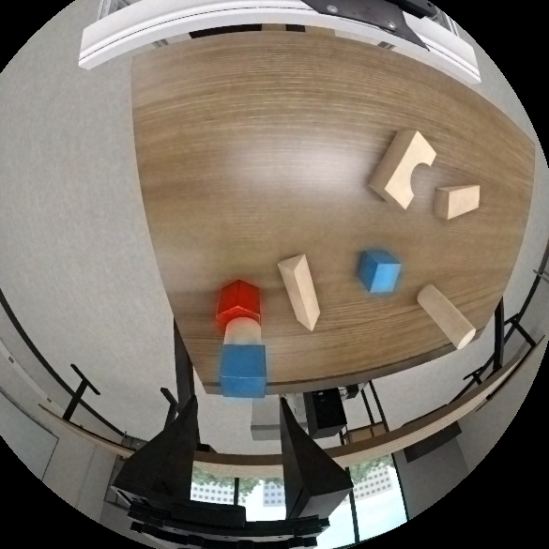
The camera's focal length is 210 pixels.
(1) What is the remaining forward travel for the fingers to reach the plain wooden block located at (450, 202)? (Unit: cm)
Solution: about 2.8 cm
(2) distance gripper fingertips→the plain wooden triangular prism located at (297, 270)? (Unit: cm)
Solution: about 11.5 cm
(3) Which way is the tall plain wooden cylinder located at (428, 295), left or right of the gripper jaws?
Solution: right
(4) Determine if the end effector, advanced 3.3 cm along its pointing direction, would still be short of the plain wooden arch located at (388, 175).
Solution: no
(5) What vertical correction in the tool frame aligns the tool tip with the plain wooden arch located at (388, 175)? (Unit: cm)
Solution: 16.2 cm up
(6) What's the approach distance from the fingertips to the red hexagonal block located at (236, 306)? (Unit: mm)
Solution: about 47 mm
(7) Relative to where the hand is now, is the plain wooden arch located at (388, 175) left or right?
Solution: right
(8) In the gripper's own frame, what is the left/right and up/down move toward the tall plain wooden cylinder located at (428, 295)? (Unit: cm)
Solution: 22.2 cm right; 4.9 cm up
